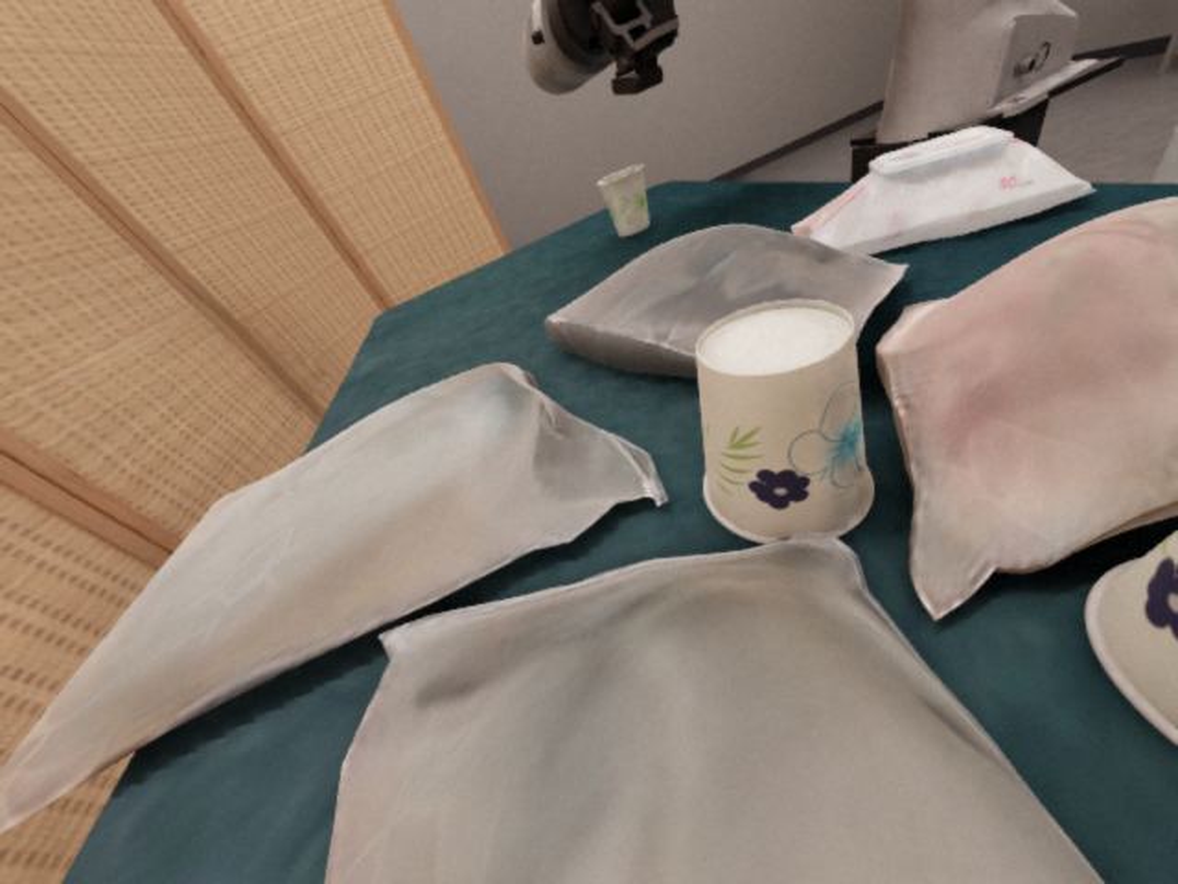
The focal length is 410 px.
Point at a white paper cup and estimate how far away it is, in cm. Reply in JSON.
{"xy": [755, 446], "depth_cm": 14.9}
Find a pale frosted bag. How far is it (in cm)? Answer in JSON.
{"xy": [461, 472], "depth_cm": 22.8}
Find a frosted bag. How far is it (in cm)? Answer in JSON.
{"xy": [1016, 411], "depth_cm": 14.8}
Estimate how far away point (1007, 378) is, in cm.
15.3
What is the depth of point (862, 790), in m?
0.078
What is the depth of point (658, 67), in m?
0.336
